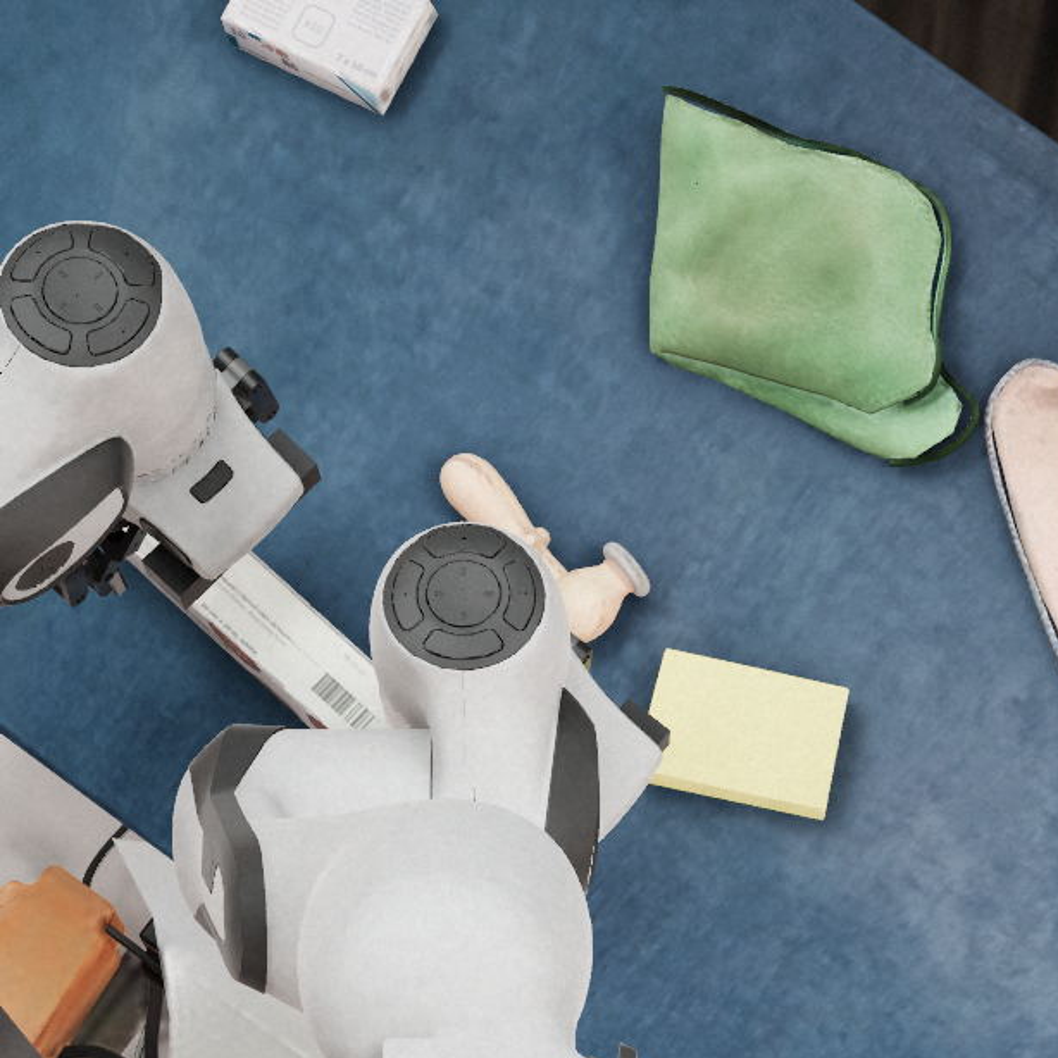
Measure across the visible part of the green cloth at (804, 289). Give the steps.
Real span ≈ 14.3 cm
Edge pixels: (755, 397), (866, 155)
Span in pixels = sqrt((866 - 755)^2 + (397 - 155)^2) = 266 px
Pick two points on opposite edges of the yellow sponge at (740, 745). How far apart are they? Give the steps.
Real span ≈ 7.0 cm
Edge pixels: (729, 800), (757, 668)
Span in pixels = sqrt((757 - 729)^2 + (800 - 668)^2) = 135 px
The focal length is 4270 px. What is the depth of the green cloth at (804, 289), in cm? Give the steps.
Distance from the camera = focal length * real span / span in pixels = 4270 * 14.3 / 266 = 229.6 cm
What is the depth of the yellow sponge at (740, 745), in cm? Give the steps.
Distance from the camera = focal length * real span / span in pixels = 4270 * 7.0 / 135 = 221.4 cm
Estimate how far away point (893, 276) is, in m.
2.27
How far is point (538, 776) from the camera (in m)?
1.83
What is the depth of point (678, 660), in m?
2.22
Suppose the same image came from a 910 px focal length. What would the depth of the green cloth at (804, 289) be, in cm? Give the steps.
Distance from the camera = focal length * real span / span in pixels = 910 * 14.3 / 266 = 48.9 cm
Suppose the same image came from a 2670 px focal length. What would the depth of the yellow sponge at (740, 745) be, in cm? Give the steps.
Distance from the camera = focal length * real span / span in pixels = 2670 * 7.0 / 135 = 138.4 cm
